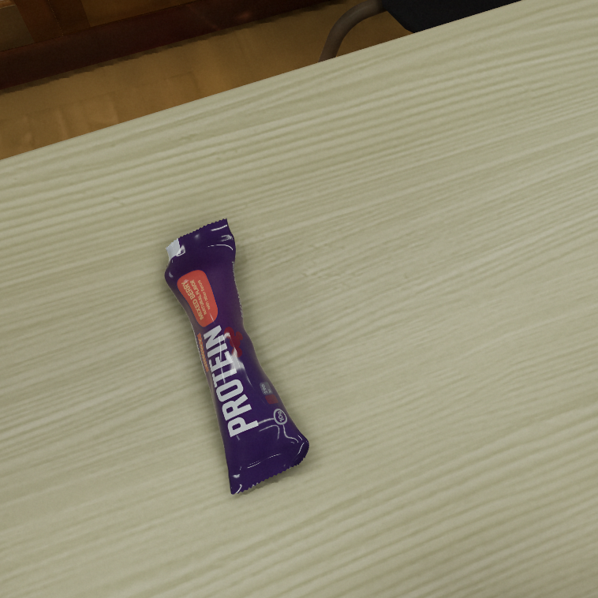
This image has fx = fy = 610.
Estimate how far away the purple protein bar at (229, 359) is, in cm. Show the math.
Real size ≈ 14.4 cm
Edge pixels: (184, 235), (272, 476)
Apparent size = √((272 − 184)² + (476 − 235)²) = 257 px
Depth = focal length × real size / apparent size = 610 × 14.4 / 257 = 34.2 cm
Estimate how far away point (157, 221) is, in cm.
38.1
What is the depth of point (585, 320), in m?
0.363
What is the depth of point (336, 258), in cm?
37.4
